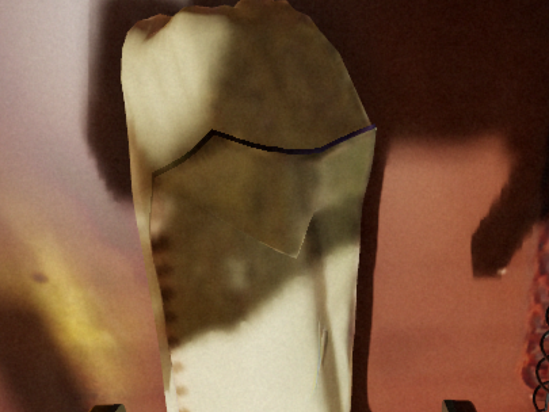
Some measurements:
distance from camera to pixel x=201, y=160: 11 cm
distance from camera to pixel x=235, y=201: 11 cm
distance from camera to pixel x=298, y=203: 11 cm
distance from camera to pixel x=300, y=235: 12 cm
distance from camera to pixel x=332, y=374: 17 cm
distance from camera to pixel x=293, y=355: 15 cm
